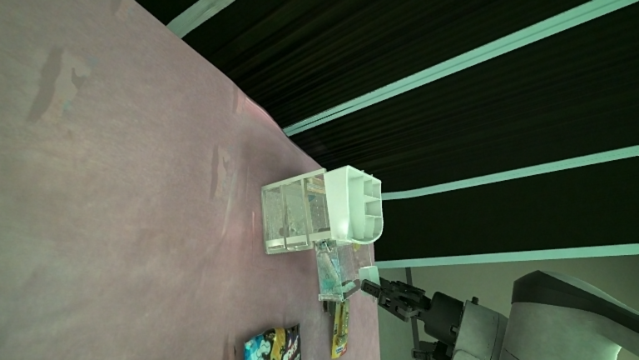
<question>What depth does the camera see the yellow blister package at (339, 339) at? Use centimetres. A rough figure will do. Answer in JSON.</question>
<answer>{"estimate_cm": 74}</answer>
<question>What's the front-to-back distance from the point at (268, 322) to the point at (453, 149), relative to the camera? Use centimetres. A rough figure will do. Answer in JSON.</question>
<answer>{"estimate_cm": 50}</answer>
<question>Need depth of the point at (188, 143) from the camera. Use centimetres. A rough figure will do. Answer in JSON.</question>
<answer>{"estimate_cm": 50}</answer>
<question>Based on this photo, what's the distance between the point at (361, 47) and the yellow blister package at (339, 339)? Use centimetres. A rough figure will do. Answer in JSON.</question>
<answer>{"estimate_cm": 90}</answer>
